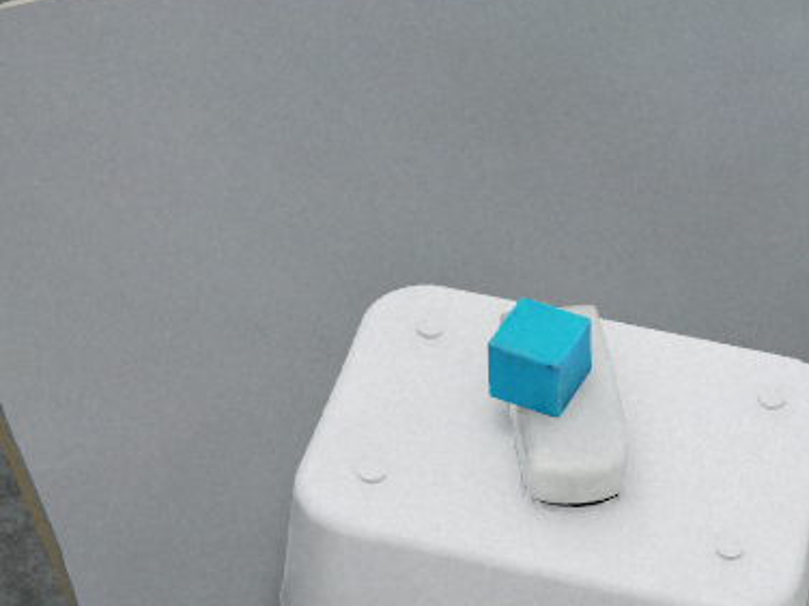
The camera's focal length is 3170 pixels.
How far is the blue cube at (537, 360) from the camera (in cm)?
160.0
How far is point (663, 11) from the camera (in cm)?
203.4
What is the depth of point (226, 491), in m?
1.70
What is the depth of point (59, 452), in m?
1.71
